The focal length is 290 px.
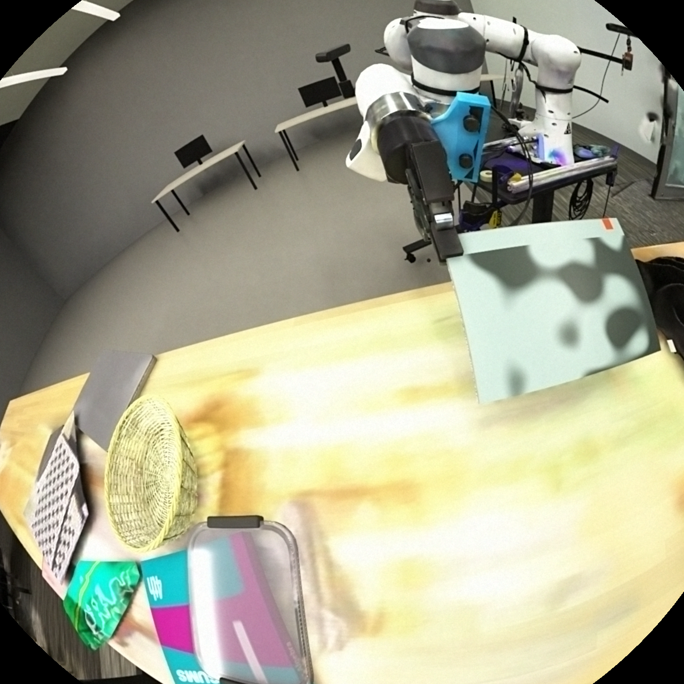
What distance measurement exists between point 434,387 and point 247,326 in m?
1.90

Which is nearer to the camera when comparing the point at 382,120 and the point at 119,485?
the point at 382,120

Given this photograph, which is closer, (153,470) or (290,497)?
(290,497)

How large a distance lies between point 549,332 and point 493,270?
0.245ft

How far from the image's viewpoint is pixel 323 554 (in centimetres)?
23.8

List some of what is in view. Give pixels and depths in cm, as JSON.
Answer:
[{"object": "green packet", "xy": [105, 580], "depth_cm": 23.3}, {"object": "thin book", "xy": [533, 325], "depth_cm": 21.6}, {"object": "woven basket", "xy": [180, 523], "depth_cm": 25.9}]

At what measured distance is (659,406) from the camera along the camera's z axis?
186 millimetres

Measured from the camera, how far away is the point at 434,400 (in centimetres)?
30.1

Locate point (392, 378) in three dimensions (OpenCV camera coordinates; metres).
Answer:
(0.058, 0.042, 0.335)

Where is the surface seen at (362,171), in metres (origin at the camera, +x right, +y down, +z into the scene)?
(0.028, -0.230, 0.352)

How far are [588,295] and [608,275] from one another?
40 millimetres

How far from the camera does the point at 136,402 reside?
1.226 feet

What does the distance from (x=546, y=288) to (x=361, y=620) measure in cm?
34.9

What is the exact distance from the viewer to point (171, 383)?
460 mm

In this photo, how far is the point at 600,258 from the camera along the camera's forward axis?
0.21 m

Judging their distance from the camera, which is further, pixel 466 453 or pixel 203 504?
pixel 203 504

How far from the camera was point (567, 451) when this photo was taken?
21.6cm

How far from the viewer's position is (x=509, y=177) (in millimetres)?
550
